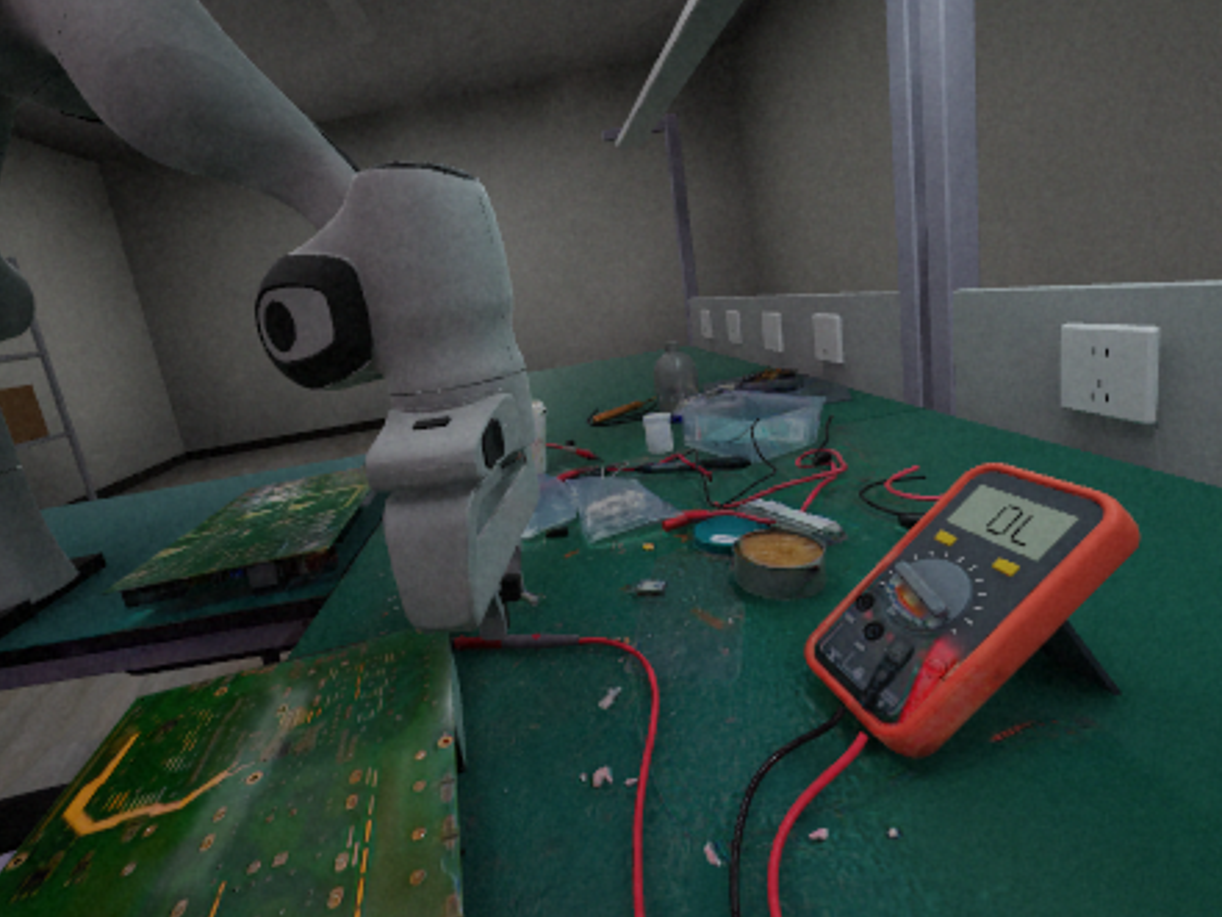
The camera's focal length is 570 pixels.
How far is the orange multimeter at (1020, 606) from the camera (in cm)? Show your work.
Real size ≈ 14.5 cm
Endpoints: (884, 743), (1121, 506)
Apparent size = sqrt((1121 - 884)^2 + (743 - 506)^2) = 335 px
Depth = focal length * real size / apparent size = 570 * 14.5 / 335 = 24.7 cm
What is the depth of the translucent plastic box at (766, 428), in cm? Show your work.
Real size ≈ 16.8 cm
Endpoints: (684, 422), (816, 433)
Apparent size = sqrt((816 - 684)^2 + (433 - 422)^2) = 132 px
Depth = focal length * real size / apparent size = 570 * 16.8 / 132 = 72.5 cm
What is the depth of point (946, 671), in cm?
25.5
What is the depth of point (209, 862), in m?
0.23
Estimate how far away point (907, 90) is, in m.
0.72
